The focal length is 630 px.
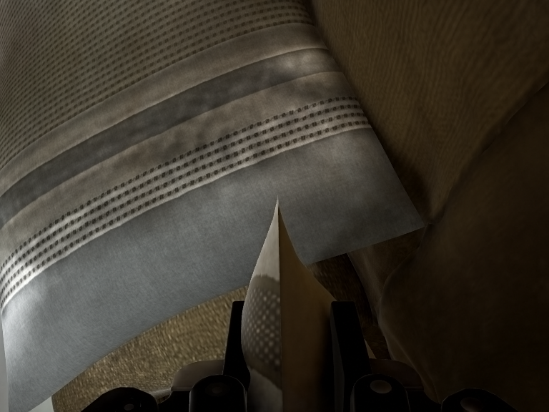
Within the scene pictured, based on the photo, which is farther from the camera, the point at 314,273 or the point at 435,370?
the point at 314,273

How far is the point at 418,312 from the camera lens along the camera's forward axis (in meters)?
0.494

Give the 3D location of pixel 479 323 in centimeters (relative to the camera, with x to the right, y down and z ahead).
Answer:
(10.9, 6.3, 33.3)

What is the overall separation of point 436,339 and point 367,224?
0.105m

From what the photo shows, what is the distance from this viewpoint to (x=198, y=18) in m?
0.466

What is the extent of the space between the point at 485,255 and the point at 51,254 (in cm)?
29.4

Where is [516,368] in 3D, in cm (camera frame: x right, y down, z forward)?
(11.1, 7.4, 28.6)

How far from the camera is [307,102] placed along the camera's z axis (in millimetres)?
430

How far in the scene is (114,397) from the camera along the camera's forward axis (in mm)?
134

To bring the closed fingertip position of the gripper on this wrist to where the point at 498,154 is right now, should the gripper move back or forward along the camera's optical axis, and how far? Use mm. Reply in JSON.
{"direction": "forward", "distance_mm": 99}

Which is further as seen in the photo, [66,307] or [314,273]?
[314,273]

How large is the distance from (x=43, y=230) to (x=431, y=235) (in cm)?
27.3

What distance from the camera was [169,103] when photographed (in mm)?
445

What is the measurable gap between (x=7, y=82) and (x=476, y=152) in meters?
0.432

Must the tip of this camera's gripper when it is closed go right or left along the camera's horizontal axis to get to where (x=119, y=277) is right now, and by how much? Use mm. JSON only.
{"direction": "left", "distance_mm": 111}

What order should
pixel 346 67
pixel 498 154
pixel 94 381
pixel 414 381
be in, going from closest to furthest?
pixel 414 381 < pixel 498 154 < pixel 346 67 < pixel 94 381

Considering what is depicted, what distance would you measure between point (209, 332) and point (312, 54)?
0.380 meters

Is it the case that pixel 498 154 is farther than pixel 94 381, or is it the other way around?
pixel 94 381

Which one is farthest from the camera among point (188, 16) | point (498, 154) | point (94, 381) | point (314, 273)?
point (94, 381)

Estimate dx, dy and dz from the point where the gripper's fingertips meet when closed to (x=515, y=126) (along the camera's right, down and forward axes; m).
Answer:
(0.097, -0.070, 0.082)

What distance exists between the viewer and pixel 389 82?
378mm

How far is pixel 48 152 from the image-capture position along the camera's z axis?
465 millimetres

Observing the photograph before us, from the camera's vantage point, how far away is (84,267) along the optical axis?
431 millimetres

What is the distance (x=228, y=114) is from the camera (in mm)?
431

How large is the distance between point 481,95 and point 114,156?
0.262 meters

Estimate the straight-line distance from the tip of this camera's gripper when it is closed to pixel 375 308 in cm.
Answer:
55.1

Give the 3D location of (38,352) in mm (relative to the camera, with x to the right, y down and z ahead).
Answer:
(-173, 108, 458)
